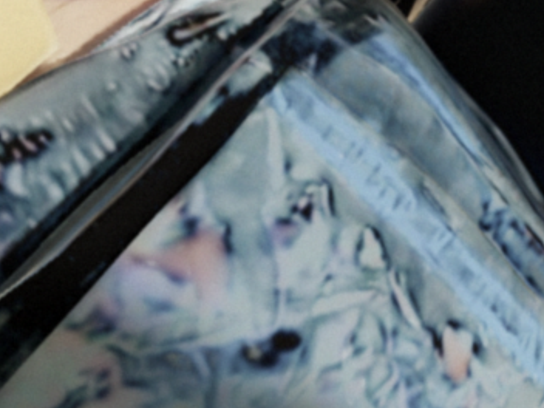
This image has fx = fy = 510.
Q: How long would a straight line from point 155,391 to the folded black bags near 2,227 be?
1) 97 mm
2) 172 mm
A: 1
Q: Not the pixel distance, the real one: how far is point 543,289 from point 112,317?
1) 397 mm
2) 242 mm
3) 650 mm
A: 2
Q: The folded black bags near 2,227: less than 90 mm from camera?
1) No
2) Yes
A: 1
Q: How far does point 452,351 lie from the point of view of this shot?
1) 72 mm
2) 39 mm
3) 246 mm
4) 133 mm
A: 3
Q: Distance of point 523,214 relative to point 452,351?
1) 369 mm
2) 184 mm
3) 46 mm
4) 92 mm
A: 4
